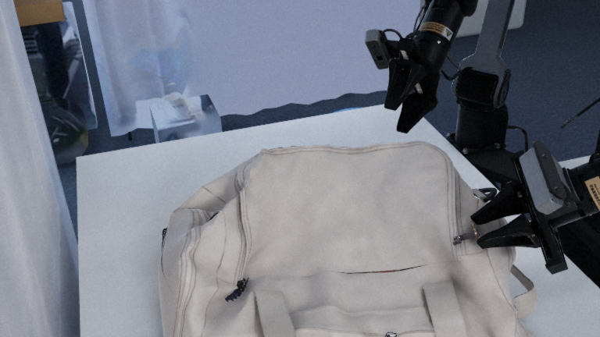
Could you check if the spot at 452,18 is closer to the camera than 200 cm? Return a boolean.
True
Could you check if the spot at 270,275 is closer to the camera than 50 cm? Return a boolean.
False
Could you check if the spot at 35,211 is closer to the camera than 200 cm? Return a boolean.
True
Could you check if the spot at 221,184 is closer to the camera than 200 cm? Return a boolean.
True
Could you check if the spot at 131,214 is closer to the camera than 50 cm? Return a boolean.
False
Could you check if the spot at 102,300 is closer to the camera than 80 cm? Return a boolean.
False
